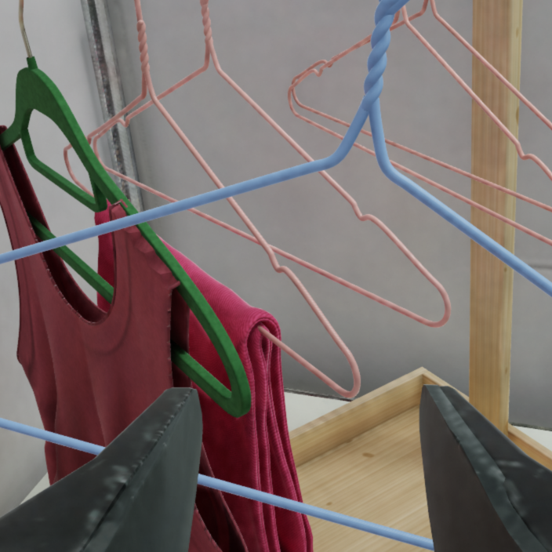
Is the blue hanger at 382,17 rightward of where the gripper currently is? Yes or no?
Yes
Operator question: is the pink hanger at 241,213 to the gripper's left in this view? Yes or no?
Yes
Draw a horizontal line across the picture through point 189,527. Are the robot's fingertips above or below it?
In the picture, the robot's fingertips are above point 189,527.
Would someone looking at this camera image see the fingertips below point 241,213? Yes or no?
Yes.
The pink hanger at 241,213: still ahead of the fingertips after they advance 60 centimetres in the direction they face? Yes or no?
No
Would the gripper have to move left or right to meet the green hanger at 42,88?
Relative to the end effector, the green hanger at 42,88 falls on the left.
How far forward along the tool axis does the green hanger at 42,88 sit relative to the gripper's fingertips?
Looking down the gripper's axis, the fingertips are behind the green hanger at 42,88 by 30.4 centimetres.
